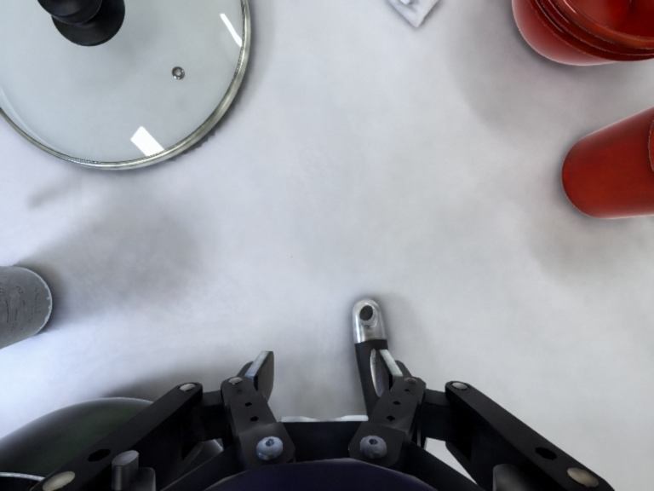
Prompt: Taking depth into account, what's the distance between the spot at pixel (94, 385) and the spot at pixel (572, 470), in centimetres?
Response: 34.6 centimeters.

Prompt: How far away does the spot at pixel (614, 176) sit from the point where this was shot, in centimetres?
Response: 20.8 centimeters.

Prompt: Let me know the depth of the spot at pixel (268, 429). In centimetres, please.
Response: 7.7 centimeters.

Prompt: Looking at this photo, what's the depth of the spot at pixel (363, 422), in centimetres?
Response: 8.0 centimeters.

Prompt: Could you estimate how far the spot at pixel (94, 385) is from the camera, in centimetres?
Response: 26.3 centimeters.

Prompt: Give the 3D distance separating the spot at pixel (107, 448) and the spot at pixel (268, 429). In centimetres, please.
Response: 4.6 centimeters.

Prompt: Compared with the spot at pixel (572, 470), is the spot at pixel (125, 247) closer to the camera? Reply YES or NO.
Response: NO.

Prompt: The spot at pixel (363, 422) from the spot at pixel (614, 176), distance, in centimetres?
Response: 25.9 centimeters.

